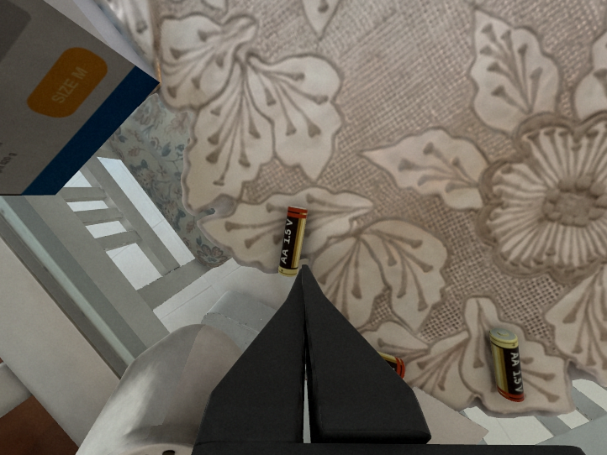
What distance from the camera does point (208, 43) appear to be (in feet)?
0.45

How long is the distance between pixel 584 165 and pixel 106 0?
336 millimetres

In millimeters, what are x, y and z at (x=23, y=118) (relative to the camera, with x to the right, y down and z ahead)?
(-151, -58, 105)

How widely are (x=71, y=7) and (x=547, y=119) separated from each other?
0.27 metres

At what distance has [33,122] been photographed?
0.11 metres

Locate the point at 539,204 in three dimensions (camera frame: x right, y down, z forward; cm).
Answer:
(15.8, -1.5, 14.2)

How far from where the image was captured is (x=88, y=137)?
138 mm

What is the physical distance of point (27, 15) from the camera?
7.9 centimetres

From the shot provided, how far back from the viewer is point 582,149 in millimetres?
137

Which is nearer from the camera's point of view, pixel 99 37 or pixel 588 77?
pixel 99 37

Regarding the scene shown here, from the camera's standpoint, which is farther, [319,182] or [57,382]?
[57,382]

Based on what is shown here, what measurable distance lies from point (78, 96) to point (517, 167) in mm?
274

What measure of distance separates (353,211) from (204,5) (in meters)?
0.17

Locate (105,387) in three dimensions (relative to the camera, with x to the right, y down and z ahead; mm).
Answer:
(-185, 150, 186)

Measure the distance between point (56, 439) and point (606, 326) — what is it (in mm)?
1420

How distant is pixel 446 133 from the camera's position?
0.14 metres

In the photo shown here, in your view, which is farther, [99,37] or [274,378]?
[99,37]

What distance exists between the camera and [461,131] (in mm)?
138

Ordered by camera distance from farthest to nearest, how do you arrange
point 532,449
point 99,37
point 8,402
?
point 8,402, point 99,37, point 532,449

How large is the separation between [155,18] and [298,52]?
3.95 inches

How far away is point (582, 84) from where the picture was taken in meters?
0.13

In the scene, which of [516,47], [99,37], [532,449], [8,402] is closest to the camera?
[532,449]

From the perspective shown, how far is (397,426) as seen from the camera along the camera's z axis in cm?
3.6
